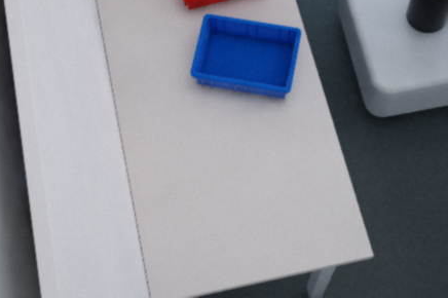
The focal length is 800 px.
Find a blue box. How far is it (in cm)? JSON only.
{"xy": [253, 69], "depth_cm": 198.0}
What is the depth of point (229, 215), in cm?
183.7
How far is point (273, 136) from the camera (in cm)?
190.9
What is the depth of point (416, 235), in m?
2.53
